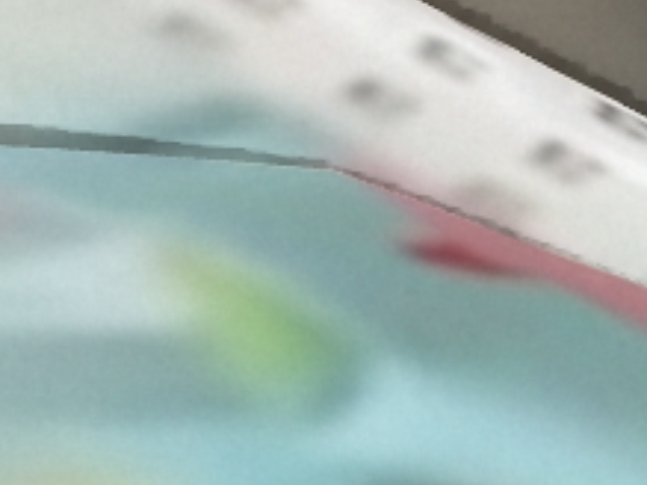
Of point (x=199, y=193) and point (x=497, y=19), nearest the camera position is point (x=199, y=193).
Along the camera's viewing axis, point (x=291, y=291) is 40.7 cm out.
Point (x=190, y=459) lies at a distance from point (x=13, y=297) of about 2.2 cm.
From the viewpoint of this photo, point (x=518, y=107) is 44.0 cm away.
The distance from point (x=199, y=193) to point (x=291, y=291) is 1.5 cm.
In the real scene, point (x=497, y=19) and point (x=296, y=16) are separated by 5.1 cm, point to point.
